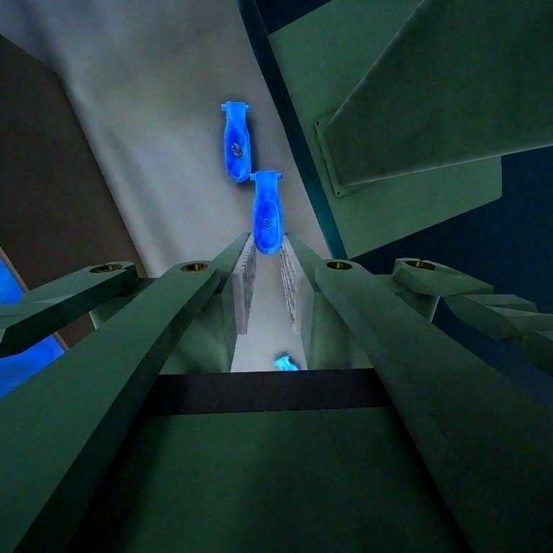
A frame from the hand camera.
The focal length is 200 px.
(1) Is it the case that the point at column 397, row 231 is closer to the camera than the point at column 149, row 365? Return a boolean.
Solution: False
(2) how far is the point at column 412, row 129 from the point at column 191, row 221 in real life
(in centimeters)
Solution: Somewhere around 26.7 cm.
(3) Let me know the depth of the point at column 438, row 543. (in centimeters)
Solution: About 1.3 cm.
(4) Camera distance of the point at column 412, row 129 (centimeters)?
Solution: 23.3 cm.
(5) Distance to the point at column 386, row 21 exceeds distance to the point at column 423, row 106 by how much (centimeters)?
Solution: By about 21.7 cm.
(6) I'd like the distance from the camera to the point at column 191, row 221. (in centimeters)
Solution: 15.3 cm, roughly.
